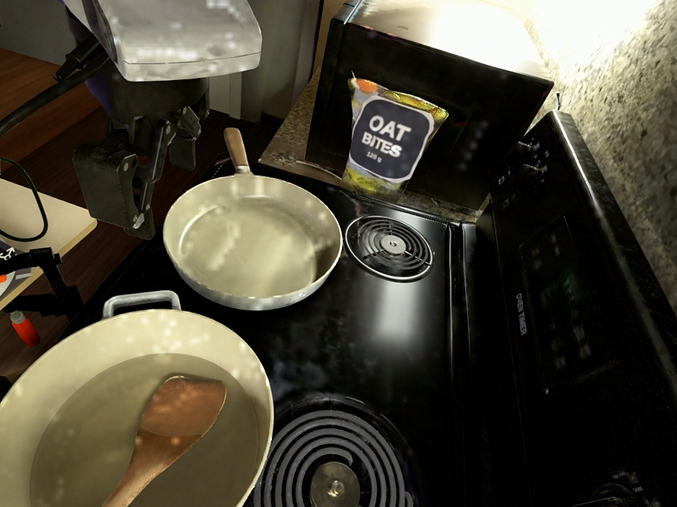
Q1. Give me the range from the camera to the frying pan seen at (247, 215). (in cm) Number only.
A1. 75.5

Q2. What's the distance to the burner knob seen at (526, 176) from the camera position in cm? Number only.
A2. 63.2

Q3. Which is nearer to us in this shot, the wooden spatula seen at (163, 448) or the spot at pixel (297, 241)?
A3. wooden spatula seen at (163, 448)

